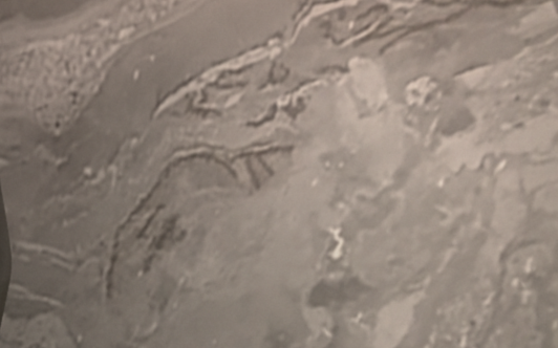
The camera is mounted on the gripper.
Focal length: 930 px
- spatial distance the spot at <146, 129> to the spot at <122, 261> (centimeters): 4.0
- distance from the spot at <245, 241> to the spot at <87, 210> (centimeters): 4.9
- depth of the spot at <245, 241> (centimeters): 25.4
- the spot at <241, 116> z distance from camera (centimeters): 26.7
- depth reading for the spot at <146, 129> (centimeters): 27.2
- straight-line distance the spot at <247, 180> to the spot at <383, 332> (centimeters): 5.7
